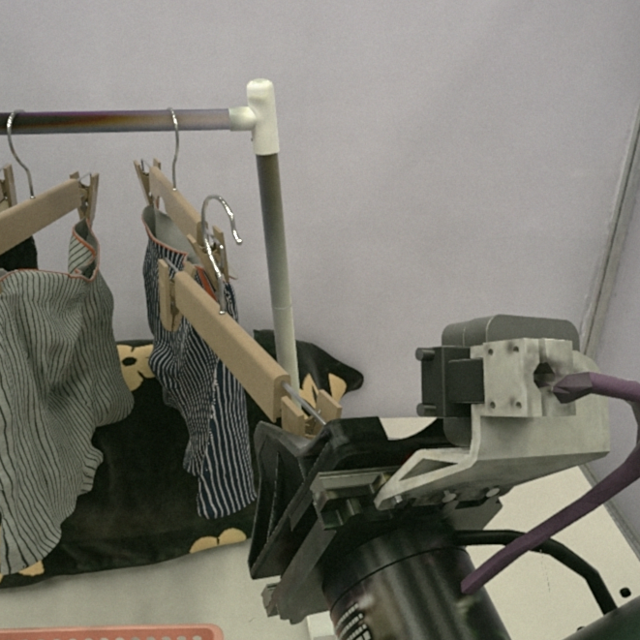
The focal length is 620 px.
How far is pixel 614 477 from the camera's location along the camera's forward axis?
183 millimetres

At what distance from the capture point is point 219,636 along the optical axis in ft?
2.00

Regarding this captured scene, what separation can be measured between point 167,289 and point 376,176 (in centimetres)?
49.5

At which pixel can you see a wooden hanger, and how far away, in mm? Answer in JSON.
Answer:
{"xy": [178, 207], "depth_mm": 572}

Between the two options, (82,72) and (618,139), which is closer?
(82,72)

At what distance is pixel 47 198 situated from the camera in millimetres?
587

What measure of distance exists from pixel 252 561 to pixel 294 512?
0.180ft

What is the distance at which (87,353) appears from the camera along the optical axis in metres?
0.68

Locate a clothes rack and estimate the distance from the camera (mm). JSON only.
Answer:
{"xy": [237, 120], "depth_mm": 570}

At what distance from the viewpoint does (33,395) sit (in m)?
0.55

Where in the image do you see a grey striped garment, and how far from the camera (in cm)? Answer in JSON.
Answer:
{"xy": [43, 328], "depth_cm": 53.8}

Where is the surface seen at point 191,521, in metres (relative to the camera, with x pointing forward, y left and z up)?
(0.783, 0.161, -0.252)

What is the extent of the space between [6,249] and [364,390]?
0.67 m

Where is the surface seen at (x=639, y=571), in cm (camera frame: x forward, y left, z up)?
(79.6, -41.4, -32.6)

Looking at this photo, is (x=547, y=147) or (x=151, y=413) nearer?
(x=151, y=413)

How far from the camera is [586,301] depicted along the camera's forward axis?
1017 millimetres

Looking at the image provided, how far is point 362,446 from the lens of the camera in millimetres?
213

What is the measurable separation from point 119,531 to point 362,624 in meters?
0.62

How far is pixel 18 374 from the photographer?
1.690 ft

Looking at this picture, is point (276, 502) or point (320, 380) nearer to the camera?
point (276, 502)
